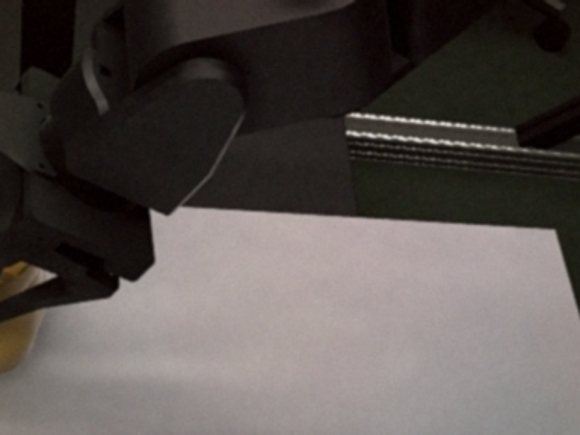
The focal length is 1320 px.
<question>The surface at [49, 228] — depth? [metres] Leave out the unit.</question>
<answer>0.568</answer>
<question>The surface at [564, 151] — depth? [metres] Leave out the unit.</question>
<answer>1.921</answer>
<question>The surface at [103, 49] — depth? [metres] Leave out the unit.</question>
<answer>0.585</answer>
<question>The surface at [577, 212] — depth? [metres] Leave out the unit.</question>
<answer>1.912</answer>
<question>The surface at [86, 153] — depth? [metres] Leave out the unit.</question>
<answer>0.558</answer>
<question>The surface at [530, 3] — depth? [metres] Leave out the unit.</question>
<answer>2.127</answer>
